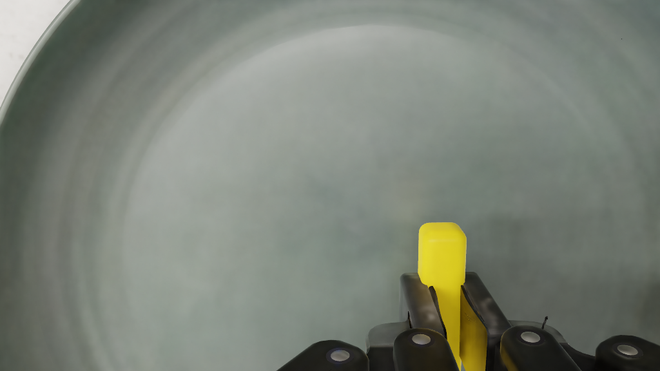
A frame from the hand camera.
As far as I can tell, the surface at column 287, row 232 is 198 mm from the camera.
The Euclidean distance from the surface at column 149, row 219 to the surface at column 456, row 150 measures 110 mm.
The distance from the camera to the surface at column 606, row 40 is 175 mm.
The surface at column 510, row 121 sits 189 mm from the camera.
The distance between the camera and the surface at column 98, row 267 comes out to 202 mm.
